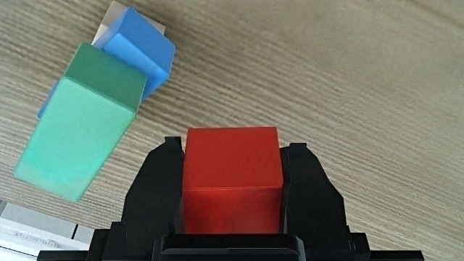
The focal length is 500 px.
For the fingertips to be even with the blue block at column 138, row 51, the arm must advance 5.9 cm.
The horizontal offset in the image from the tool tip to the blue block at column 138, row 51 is 3.8 cm left.
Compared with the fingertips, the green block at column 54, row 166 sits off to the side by 7.1 cm left.
